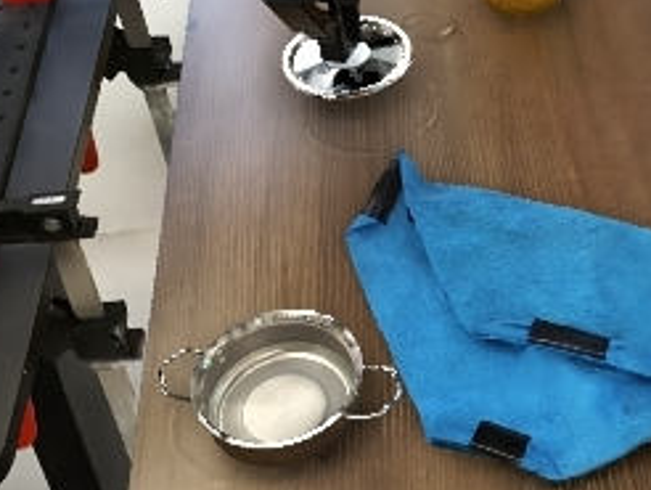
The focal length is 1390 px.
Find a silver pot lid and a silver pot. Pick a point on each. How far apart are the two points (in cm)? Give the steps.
Silver pot lid: at (392, 43), depth ≈ 105.4 cm
Silver pot: at (305, 385), depth ≈ 83.1 cm
Difference across the image ≈ 20.9 cm
Depth difference = 105.4 - 83.1 = 22.3 cm
Distance = √(difference across the image² + depth difference²) = √(20.9² + 22.3²) = 30.6 cm
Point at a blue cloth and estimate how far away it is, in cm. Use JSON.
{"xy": [562, 393], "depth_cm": 81.8}
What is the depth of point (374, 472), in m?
0.782
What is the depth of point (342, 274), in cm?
90.1
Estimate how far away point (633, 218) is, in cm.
92.9
